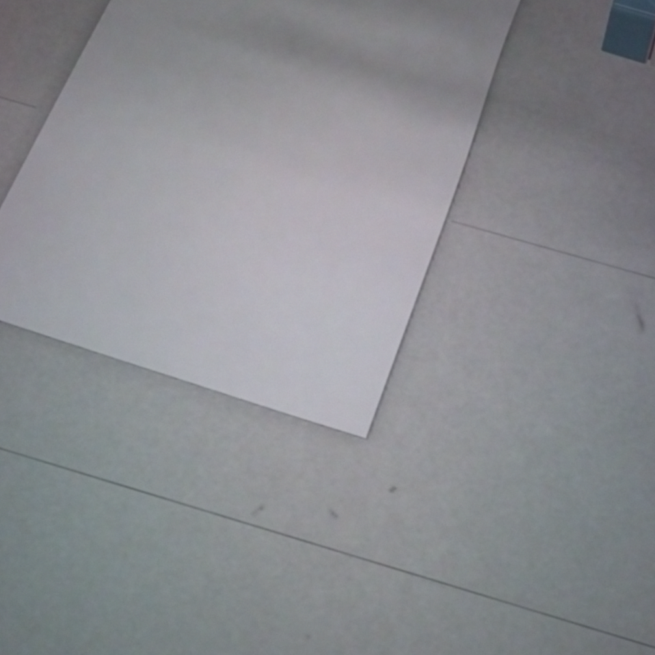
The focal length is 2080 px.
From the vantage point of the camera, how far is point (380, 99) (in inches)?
20.73

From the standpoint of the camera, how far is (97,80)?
0.525 metres

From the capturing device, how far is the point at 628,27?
1.209 feet

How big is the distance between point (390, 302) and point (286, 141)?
0.052 meters

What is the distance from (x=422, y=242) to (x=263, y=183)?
4.2cm

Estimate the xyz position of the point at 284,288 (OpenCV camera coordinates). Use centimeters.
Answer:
(-1.0, -0.9, 50.0)

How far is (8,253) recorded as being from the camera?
50.1cm

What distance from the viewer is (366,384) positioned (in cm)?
48.9

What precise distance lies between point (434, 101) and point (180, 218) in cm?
7.3

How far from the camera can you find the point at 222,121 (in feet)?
1.711

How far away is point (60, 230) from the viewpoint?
1.657 ft

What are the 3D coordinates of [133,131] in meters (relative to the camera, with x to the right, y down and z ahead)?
(-0.048, -0.049, 0.519)

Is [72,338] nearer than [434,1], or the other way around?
[72,338]

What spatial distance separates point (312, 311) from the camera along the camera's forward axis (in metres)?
0.497

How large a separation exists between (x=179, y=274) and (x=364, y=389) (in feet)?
0.176

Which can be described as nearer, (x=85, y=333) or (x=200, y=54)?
(x=85, y=333)

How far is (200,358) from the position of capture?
491 millimetres

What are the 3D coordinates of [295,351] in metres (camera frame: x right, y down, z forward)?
(-0.008, 0.006, 0.492)

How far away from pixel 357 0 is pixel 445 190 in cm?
6.1
